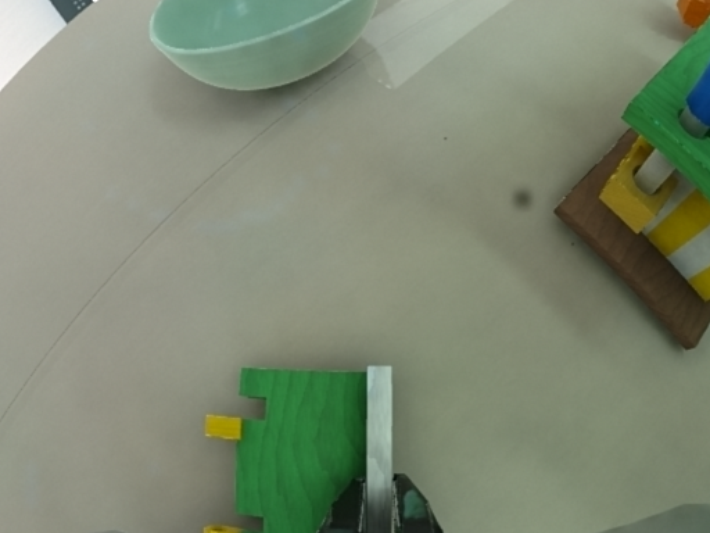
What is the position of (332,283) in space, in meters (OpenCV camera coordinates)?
(-0.009, 0.007, 0.164)

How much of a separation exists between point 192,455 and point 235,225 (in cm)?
10.6

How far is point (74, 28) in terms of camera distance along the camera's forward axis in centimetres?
31.5

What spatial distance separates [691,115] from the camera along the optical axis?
74mm

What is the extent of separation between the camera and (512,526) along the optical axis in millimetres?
120

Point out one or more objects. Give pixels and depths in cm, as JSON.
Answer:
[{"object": "green bowl", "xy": [223, 40], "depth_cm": 22.0}]

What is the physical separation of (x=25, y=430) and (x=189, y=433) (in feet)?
0.405

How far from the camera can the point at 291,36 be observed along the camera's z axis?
149 mm

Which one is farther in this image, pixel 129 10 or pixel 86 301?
pixel 129 10

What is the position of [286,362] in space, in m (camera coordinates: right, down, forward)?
(-0.028, 0.039, 0.155)

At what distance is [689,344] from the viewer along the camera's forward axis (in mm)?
121

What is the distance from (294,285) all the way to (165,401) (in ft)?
0.261

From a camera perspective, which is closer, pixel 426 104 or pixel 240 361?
pixel 240 361

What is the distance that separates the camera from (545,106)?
180 mm

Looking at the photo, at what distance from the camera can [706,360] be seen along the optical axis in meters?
0.125

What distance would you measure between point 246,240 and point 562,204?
140 mm

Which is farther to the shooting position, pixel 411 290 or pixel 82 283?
pixel 82 283

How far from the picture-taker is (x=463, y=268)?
158 mm
